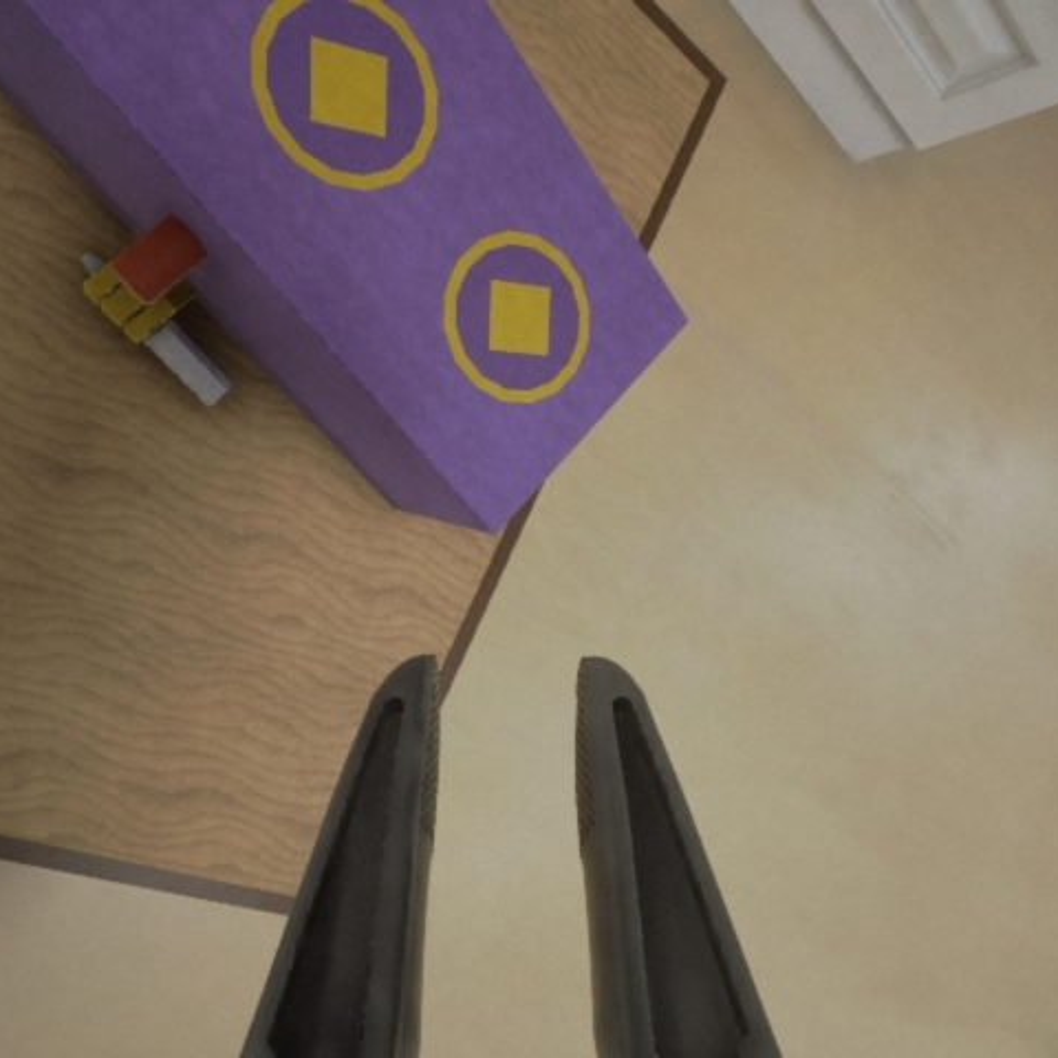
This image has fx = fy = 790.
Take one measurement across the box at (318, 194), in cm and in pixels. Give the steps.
Real size ≈ 16.1 cm
Endpoints: (116, 323), (526, 64)
Size in pixels = √((526 - 116)² + (323 - 64)²) = 485 px
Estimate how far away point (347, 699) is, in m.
0.349
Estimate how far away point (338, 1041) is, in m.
0.077
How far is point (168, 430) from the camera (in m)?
0.302
